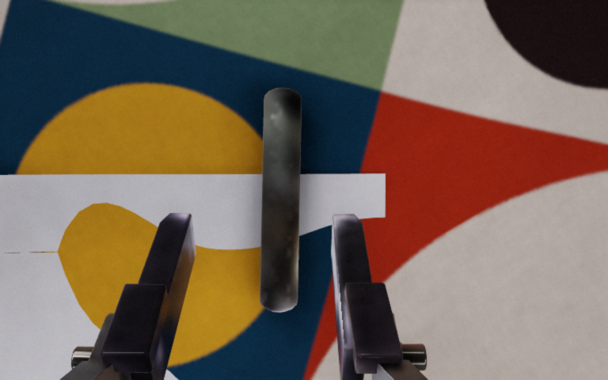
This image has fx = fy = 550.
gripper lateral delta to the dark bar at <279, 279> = right: 0.003 m
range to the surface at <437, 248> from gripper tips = 0.089 m
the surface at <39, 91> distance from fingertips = 0.130 m
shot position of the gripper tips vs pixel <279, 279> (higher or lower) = higher
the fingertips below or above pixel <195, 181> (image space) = below
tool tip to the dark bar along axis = 0.019 m
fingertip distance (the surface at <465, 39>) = 0.126 m
